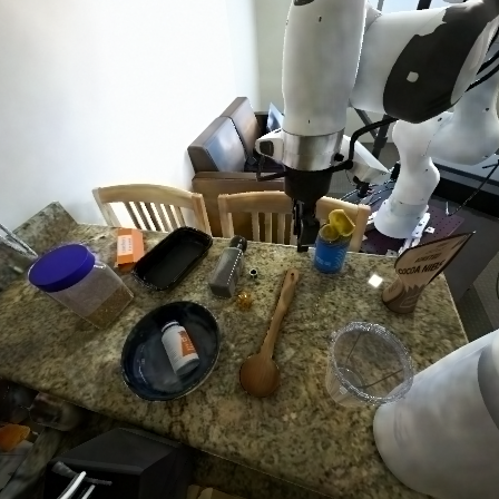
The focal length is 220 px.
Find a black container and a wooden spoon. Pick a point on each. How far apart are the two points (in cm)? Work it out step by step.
Black container: pixel (156, 273), depth ≈ 63.6 cm
Wooden spoon: pixel (263, 369), depth ≈ 43.4 cm
Offset across the image ≈ 33.7 cm
Depth offset = 63.6 - 43.4 = 20.2 cm
Total distance = √(offset across the image² + depth offset²) = √(33.7² + 20.2²) = 39.3 cm
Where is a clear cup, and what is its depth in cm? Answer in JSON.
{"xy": [358, 382], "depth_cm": 40.9}
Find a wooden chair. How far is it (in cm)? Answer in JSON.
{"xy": [172, 196], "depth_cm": 80.9}
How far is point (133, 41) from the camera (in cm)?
101.1
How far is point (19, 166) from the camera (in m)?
0.680
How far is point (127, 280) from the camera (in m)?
0.635
